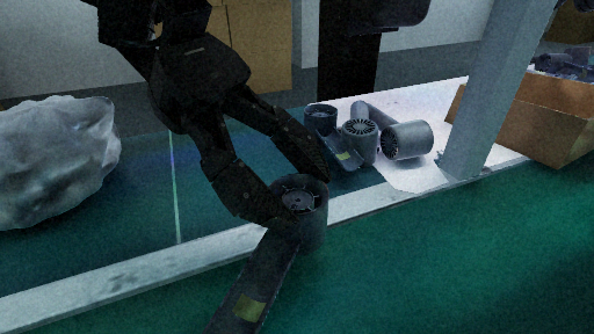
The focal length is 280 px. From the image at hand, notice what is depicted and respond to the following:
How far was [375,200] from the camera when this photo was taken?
0.39m

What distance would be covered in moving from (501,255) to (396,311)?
15.3 centimetres

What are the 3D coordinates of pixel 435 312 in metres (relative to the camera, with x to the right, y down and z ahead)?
(0.133, 0.140, 0.268)

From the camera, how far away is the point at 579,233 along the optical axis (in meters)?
0.35

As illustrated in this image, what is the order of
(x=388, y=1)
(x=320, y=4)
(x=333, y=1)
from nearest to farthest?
1. (x=388, y=1)
2. (x=333, y=1)
3. (x=320, y=4)

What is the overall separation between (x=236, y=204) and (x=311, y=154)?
0.318ft

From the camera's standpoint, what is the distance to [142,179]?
44.1cm

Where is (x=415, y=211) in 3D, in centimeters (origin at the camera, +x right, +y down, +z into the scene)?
(16.2, 6.1, 38.1)

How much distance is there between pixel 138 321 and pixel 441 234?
1.133 ft

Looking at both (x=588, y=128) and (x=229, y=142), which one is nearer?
(x=229, y=142)

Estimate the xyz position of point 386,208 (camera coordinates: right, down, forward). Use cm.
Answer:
(12.3, 5.6, 38.1)

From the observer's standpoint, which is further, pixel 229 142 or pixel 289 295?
pixel 289 295

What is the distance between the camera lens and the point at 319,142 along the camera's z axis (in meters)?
0.50

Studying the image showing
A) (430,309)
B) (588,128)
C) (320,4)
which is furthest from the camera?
(320,4)

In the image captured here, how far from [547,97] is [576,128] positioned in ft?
0.77

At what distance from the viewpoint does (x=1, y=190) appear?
0.31 metres

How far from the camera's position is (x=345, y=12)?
79.3 cm

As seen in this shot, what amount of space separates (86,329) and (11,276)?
0.405 ft

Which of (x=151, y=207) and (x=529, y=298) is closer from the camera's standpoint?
(x=529, y=298)

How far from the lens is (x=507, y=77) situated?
33.7 cm

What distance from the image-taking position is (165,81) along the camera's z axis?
22.0 centimetres

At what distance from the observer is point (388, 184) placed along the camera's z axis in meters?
0.42

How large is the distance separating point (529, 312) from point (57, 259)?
0.50m
